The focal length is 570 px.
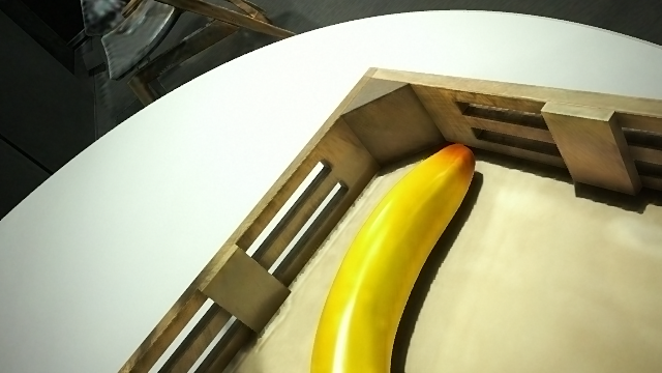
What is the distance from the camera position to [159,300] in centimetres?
41.2

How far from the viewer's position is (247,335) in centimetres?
32.6

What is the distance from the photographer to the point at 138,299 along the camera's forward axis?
0.429 metres

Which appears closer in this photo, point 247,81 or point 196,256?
point 196,256

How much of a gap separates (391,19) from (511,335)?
0.316 metres

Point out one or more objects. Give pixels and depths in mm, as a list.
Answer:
- yellow banana (356, 313): 247 mm

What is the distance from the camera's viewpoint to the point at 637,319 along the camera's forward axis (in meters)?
0.215

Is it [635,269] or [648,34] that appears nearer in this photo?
[635,269]

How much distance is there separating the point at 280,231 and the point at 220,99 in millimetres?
286

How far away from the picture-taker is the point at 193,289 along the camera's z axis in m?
0.301

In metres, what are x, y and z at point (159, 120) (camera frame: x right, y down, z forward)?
(-0.190, -0.073, 0.633)

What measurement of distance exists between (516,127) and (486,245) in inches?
2.30

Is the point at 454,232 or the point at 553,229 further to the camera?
the point at 454,232

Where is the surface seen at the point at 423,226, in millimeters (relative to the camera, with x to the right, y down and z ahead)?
(44, 19, 272)

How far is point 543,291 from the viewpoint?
0.243m

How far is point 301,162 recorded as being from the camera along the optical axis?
0.320m

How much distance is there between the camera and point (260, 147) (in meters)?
0.469

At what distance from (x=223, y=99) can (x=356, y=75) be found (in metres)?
0.172
